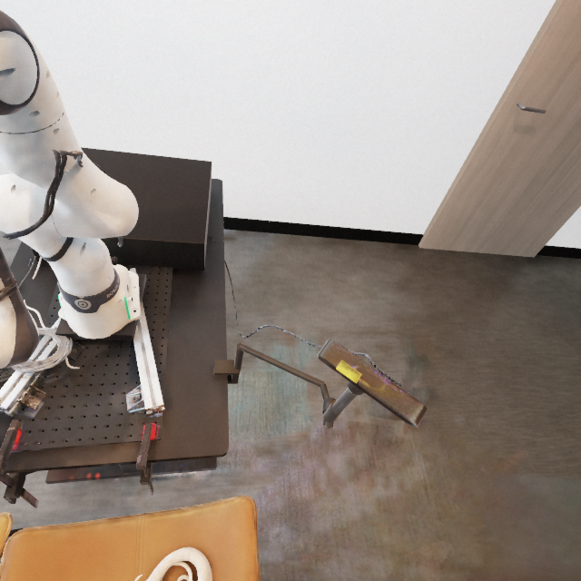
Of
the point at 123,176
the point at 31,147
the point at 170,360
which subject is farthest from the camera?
the point at 123,176

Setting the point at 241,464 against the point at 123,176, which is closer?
the point at 123,176

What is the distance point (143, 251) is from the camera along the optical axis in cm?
110.8

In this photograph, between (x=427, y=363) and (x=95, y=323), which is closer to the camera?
(x=95, y=323)

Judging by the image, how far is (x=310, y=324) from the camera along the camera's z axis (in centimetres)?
204.8

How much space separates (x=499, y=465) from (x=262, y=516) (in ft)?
3.57

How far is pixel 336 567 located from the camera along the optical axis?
1.36m

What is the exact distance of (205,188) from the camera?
127.3 centimetres

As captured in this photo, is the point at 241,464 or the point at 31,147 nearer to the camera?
the point at 31,147

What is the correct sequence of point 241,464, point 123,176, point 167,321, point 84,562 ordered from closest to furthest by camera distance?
point 84,562 < point 167,321 < point 123,176 < point 241,464

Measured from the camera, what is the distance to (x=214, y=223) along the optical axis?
1338 millimetres

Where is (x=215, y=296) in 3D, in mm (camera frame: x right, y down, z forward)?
(-223, 18, 1130)

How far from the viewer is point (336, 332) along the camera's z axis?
2042 mm

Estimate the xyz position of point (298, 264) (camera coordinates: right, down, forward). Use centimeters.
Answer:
(4.7, -15.8, 232.8)

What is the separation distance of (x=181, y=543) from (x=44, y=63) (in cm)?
84.1

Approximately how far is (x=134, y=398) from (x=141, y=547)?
296 mm

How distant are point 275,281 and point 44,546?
5.369ft

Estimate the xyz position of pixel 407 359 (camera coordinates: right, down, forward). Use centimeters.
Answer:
(61.5, 36.6, 200.5)

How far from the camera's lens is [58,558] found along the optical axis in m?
0.69

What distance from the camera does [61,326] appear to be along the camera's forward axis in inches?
35.57

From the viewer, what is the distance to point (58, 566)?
0.69 metres

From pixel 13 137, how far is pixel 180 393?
62.0cm

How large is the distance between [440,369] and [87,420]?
67.02 inches
